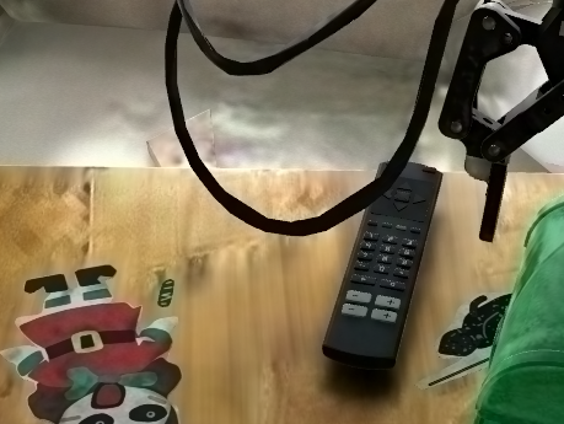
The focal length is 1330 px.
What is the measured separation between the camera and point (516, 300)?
22.90 inches

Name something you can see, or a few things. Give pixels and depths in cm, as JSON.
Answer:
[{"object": "black remote control", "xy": [375, 334], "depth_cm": 65.4}]

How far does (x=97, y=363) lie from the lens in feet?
2.17

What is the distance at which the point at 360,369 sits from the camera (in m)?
0.66

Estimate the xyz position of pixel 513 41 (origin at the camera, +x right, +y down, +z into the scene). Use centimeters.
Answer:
(9.7, -7.2, 55.5)

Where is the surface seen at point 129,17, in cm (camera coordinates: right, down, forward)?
(-20.7, -26.5, 184.6)

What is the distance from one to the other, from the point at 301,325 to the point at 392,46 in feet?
3.82

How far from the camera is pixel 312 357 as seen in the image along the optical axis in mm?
666

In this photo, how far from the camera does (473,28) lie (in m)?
0.56

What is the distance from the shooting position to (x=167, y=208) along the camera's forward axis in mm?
753

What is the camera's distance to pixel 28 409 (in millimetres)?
638

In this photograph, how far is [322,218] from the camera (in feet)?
1.52
